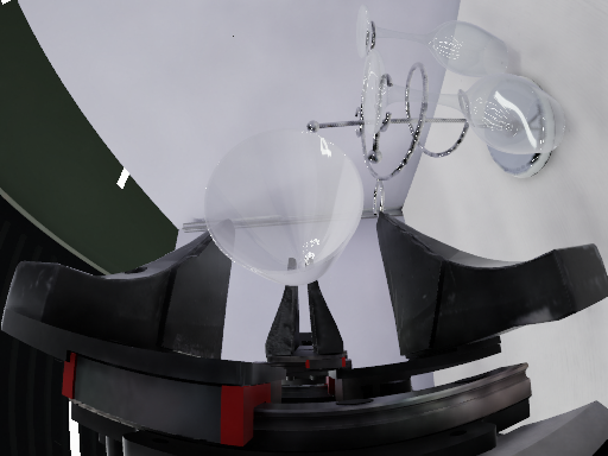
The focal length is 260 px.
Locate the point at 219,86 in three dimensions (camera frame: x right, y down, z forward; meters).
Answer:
(-0.192, -0.321, 0.514)

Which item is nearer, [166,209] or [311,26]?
[311,26]

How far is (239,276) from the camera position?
3.012 feet

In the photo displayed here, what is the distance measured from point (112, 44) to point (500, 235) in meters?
0.856

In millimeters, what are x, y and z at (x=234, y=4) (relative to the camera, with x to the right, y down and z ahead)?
(-130, -417, 352)

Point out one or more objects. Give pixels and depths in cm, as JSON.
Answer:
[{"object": "clear wine glass", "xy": [483, 59], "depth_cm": 22.0}, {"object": "wine glass rack", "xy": [373, 157], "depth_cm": 22.4}]

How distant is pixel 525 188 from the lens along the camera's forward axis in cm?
28.4

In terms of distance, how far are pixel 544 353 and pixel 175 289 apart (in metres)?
0.437

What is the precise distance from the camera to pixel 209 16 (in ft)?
1.200

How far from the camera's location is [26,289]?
0.031 metres

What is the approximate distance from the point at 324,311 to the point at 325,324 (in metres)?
0.010

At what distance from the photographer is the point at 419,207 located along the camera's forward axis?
73.8 centimetres

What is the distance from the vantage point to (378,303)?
823 mm

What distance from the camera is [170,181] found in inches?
30.78

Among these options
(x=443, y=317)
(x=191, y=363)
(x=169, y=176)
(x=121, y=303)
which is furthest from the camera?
(x=169, y=176)

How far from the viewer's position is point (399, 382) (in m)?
0.057

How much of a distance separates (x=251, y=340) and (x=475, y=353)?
83.7 cm

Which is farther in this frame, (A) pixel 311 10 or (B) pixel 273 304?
(B) pixel 273 304
